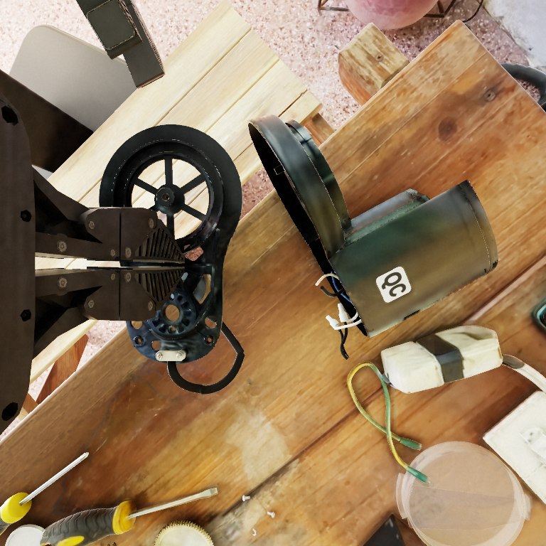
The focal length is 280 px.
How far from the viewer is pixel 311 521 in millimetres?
302

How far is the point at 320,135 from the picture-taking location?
2.153 feet

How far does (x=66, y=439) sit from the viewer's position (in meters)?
0.321

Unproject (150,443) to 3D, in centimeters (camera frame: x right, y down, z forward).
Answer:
(-13.9, 19.4, 31.4)

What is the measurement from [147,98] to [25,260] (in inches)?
29.42

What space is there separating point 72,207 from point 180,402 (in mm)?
268

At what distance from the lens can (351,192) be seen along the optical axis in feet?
0.951

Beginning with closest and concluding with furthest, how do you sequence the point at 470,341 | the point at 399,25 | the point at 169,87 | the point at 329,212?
1. the point at 329,212
2. the point at 470,341
3. the point at 169,87
4. the point at 399,25

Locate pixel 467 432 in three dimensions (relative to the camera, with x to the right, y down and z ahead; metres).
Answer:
(0.202, 0.165, 0.287)

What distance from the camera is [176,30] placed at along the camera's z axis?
3.489 ft

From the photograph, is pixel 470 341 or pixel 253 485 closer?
pixel 470 341

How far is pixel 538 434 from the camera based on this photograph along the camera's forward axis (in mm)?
268

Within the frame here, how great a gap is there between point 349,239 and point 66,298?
0.218 meters

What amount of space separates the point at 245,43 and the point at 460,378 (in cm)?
76.1

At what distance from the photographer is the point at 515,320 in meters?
0.280

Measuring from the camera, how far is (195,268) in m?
0.211

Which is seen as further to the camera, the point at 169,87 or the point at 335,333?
the point at 169,87
